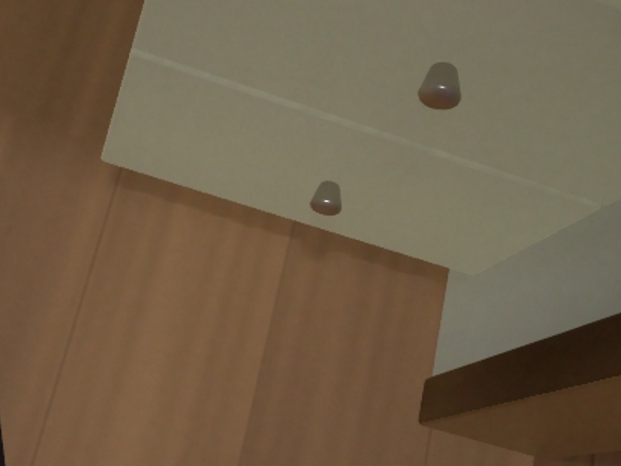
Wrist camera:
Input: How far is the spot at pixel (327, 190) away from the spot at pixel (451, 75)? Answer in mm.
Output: 195
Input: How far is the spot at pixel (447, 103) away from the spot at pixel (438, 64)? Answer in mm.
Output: 22
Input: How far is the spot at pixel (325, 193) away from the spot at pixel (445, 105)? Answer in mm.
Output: 185
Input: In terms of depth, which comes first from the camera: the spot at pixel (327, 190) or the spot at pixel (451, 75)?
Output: spot at pixel (451, 75)
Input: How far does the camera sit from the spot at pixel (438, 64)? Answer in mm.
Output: 517
